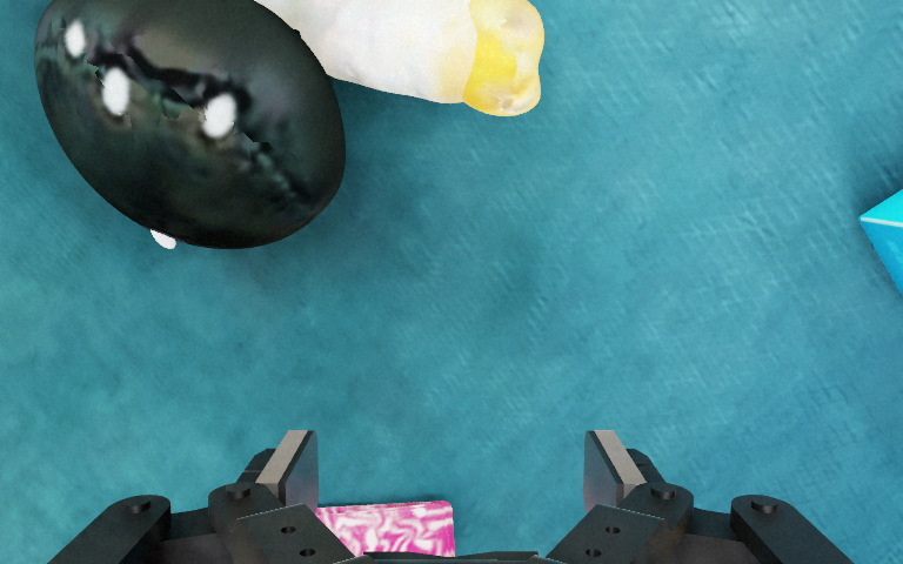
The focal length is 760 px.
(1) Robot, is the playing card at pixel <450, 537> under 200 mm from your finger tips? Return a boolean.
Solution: True
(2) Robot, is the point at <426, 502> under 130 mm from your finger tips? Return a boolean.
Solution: True
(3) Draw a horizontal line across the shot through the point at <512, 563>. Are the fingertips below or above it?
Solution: Above
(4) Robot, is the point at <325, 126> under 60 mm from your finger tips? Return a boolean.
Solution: False
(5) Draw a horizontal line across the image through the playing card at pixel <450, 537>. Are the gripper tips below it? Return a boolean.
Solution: False
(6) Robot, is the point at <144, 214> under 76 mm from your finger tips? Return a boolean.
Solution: False
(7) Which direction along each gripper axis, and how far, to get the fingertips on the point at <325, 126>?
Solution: Left by 34 mm / up by 89 mm / forward by 17 mm
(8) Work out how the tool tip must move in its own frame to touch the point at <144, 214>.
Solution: Left by 82 mm / up by 65 mm / forward by 11 mm
